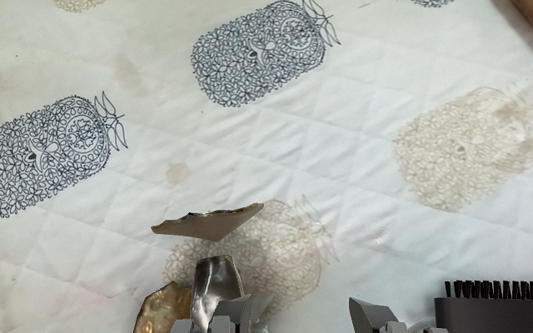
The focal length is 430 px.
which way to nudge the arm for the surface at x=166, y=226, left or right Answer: left
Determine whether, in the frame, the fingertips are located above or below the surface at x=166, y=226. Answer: below
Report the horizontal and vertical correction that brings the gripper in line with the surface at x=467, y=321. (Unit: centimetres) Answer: 11.9 cm to the right; 3.8 cm down
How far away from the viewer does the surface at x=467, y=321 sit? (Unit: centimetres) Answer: about 29.8 cm
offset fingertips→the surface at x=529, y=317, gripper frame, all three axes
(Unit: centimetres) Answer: 16.2 cm to the right; 3.5 cm down; 8.1 cm forward
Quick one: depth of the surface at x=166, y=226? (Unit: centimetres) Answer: about 28.6 cm
